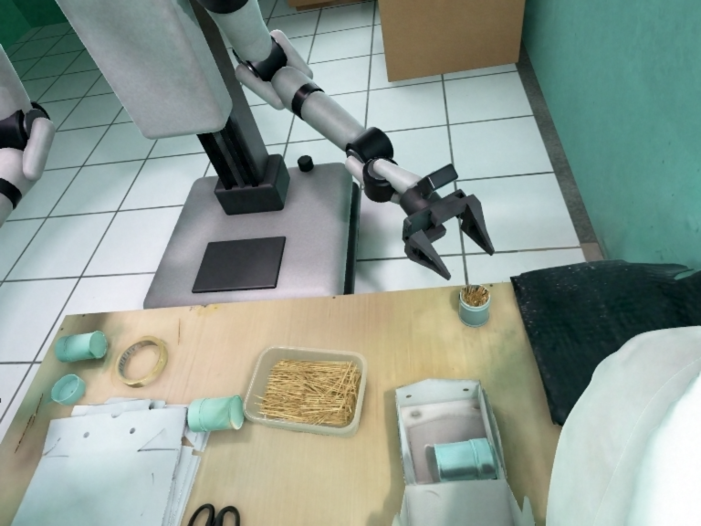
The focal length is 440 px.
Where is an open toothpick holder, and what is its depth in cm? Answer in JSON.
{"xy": [476, 317], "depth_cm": 68.7}
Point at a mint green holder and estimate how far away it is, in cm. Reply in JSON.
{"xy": [201, 420], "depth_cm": 64.5}
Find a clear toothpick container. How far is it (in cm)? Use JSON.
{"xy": [262, 370], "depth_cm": 68.1}
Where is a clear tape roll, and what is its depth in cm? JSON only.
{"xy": [151, 376], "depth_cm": 74.5}
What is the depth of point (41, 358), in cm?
120.3
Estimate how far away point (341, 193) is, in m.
1.126
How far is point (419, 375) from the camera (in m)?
0.674
